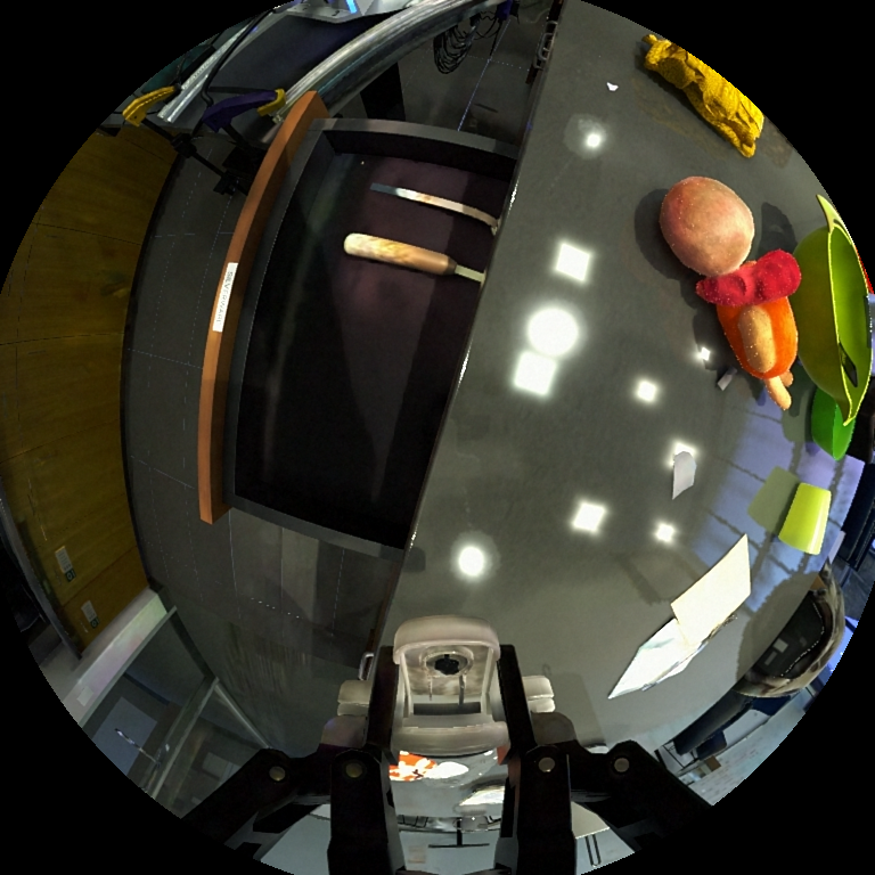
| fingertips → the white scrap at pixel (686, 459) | 256 mm |
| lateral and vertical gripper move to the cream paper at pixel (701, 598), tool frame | 332 mm right; 176 mm down |
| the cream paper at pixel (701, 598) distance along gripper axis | 133 mm |
